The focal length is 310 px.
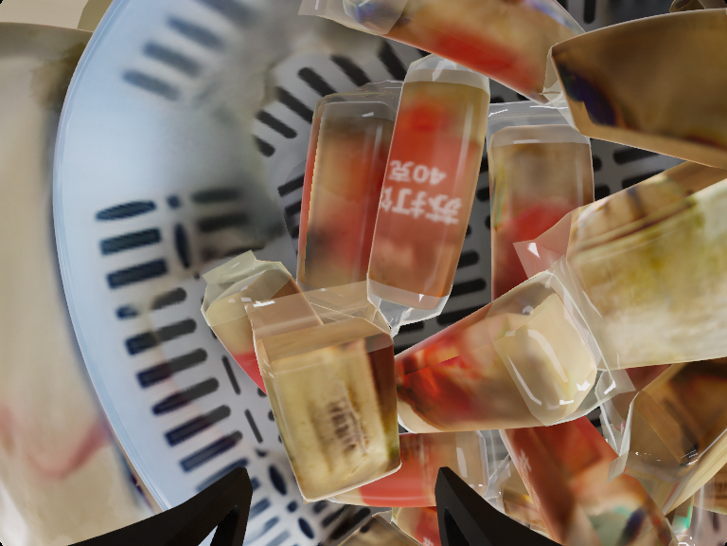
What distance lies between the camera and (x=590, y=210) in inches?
2.64

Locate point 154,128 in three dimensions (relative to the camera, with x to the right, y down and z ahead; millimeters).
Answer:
(-91, -63, 104)

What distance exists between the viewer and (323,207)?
0.387 feet

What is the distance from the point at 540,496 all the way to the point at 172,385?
14.4cm

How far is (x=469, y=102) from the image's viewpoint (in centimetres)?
8.3

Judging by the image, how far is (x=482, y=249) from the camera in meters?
0.124

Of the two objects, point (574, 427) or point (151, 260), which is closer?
point (574, 427)

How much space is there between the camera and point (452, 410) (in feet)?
0.292

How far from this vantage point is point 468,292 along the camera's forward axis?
0.426 ft

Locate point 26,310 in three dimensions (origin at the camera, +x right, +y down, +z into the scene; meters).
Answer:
(-0.146, 0.016, 0.077)

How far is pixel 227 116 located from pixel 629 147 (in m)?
0.173

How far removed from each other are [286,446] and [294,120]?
0.135 metres

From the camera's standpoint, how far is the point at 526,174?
0.087 metres

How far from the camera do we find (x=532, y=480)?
0.243 ft

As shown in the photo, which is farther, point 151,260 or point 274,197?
point 274,197

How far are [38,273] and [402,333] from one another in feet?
0.575

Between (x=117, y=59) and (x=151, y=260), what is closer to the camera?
(x=117, y=59)

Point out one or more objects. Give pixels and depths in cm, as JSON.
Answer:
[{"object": "wrapped yellow snack", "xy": [328, 417], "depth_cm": 9.8}, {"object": "red banded snack", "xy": [540, 355], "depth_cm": 5.8}]
